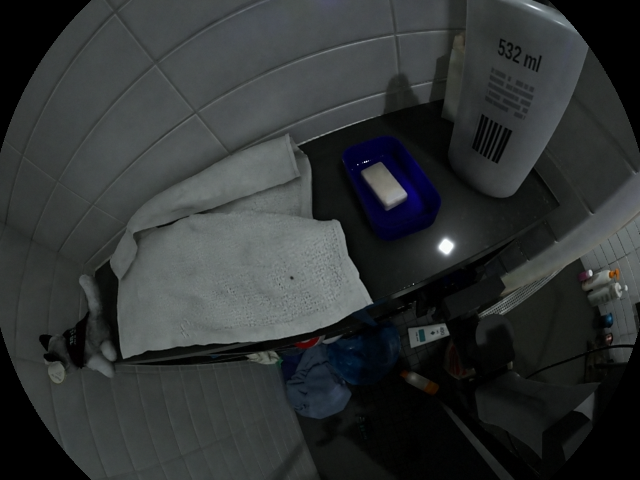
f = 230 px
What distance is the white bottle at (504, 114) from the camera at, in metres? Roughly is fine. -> 0.11m
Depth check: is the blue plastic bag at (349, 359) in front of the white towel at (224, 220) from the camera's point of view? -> no
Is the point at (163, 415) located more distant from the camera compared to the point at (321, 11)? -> yes
